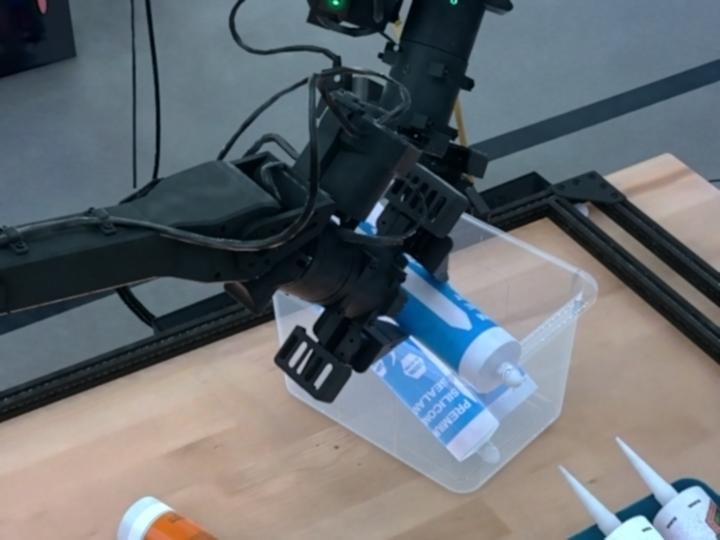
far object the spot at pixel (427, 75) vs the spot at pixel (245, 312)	The spot at pixel (245, 312)
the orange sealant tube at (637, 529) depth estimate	1.19 metres
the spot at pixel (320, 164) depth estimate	1.02 metres
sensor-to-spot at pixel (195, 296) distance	2.90 metres
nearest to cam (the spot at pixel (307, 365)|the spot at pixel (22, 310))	The spot at pixel (307, 365)
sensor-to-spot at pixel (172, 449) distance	1.40 metres
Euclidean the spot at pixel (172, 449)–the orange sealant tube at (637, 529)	0.43 metres
